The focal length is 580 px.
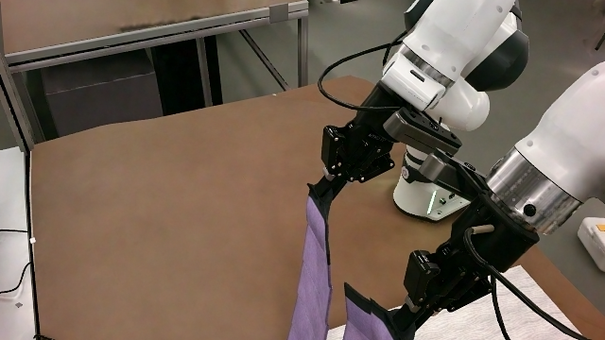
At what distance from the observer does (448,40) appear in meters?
0.714

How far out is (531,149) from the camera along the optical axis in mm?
570

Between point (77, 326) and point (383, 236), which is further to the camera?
point (383, 236)

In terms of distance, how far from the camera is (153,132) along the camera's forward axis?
6.094 feet

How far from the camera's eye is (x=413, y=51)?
0.732 m

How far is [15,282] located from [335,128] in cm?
101.9

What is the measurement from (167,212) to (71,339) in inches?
16.66

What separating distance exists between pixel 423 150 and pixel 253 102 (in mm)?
1323

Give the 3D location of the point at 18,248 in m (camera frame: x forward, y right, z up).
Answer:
(1.493, -0.726, -0.202)

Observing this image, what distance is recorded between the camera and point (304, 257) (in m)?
0.959

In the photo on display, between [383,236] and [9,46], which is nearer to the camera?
[383,236]

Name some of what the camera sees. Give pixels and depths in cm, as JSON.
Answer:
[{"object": "purple cloth", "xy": [309, 318], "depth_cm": 98.2}]

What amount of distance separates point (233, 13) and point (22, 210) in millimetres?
1316

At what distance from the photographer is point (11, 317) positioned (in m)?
1.332

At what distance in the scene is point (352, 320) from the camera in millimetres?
781

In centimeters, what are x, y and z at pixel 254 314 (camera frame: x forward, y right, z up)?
(133.7, -10.9, -33.0)

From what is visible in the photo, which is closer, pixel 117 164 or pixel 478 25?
pixel 478 25

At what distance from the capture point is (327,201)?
0.830 meters
